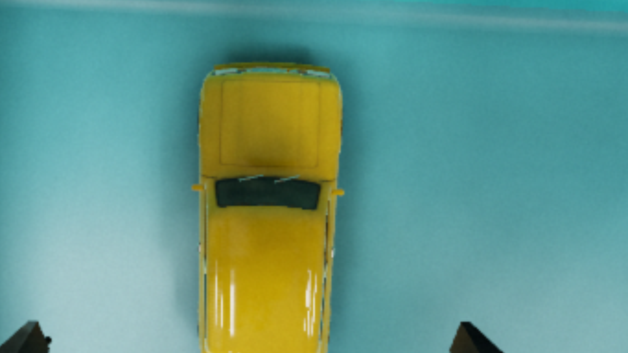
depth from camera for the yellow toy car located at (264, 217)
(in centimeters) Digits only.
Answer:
12.4
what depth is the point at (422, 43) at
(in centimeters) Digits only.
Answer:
15.8
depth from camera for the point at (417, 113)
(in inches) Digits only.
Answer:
6.4
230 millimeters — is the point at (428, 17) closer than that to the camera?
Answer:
Yes.
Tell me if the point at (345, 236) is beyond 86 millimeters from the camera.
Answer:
Yes.
